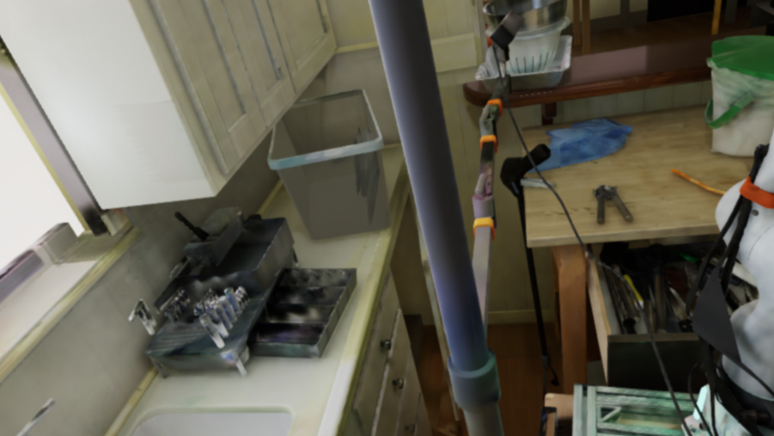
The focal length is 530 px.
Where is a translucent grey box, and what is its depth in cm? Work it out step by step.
Position in the image: (348, 182)
Opposite edges: (280, 177), (382, 156)
Size in pixels = √((382 − 280)² + (177 − 156)²) = 104 px
Actual size ≈ 25.3 cm
Depth = focal length × actual size ÷ size in pixels = 530 × 25.3 ÷ 104 = 128.9 cm
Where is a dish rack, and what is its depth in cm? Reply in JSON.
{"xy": [233, 302], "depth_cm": 103.9}
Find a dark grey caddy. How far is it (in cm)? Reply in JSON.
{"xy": [318, 300], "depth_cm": 119.7}
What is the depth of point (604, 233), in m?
1.192
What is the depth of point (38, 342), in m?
0.868
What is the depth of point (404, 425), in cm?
144.2
